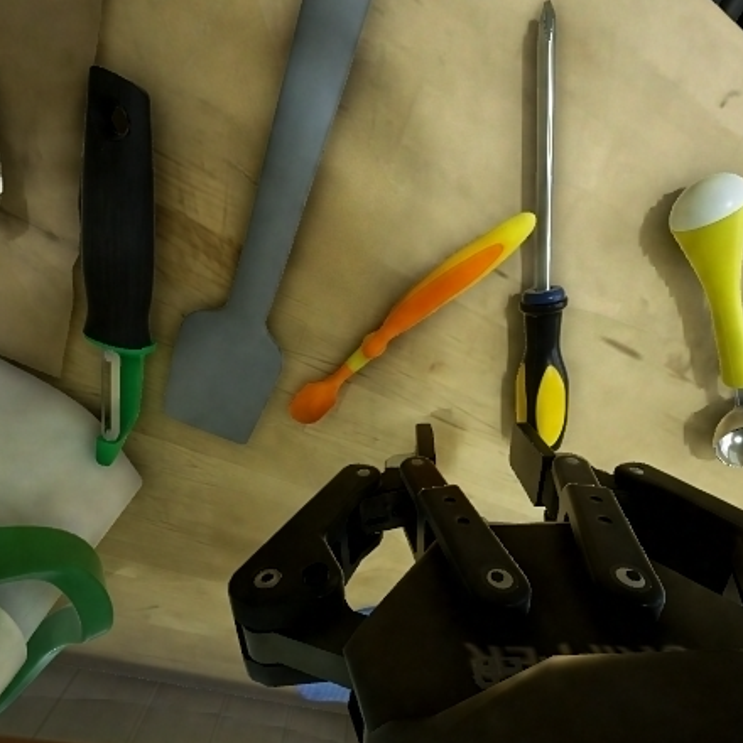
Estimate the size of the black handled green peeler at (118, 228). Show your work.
Physical size ~ 18.0 cm
Opposite edges: (118, 74), (118, 455)
Apparent size = 455 - 74 = 381 px
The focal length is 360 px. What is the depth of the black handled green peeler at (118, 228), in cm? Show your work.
Depth = focal length * physical size / apparent size = 360 * 18.0 / 381 = 17.0 cm
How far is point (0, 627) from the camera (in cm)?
13.2
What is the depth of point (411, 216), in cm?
17.1
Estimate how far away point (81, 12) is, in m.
0.132
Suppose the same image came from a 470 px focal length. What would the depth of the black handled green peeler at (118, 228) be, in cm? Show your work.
Depth = focal length * physical size / apparent size = 470 * 18.0 / 381 = 22.2 cm
